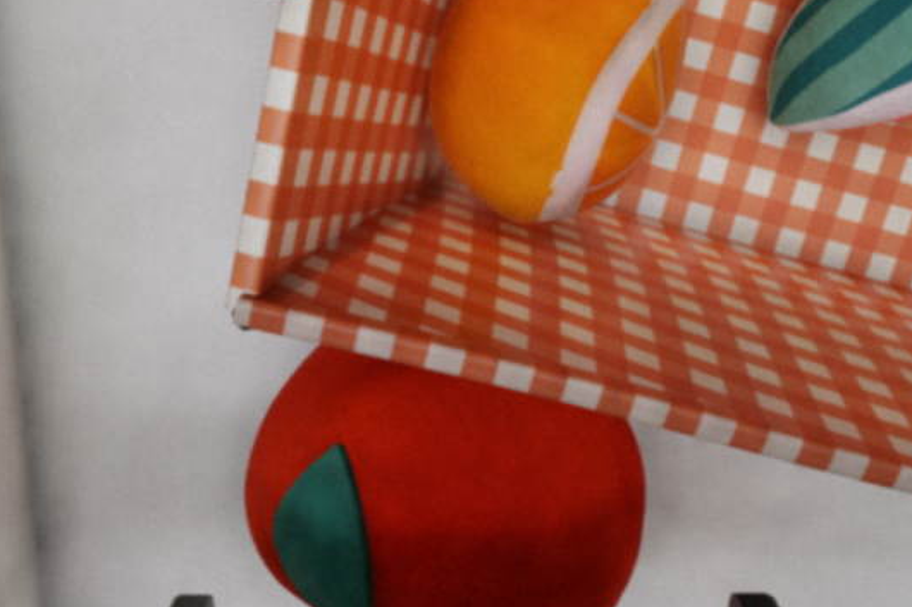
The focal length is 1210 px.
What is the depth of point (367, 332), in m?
0.18
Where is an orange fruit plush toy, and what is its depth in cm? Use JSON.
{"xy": [551, 112], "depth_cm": 20.3}
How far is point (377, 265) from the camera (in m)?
0.20
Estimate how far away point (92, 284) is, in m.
0.28
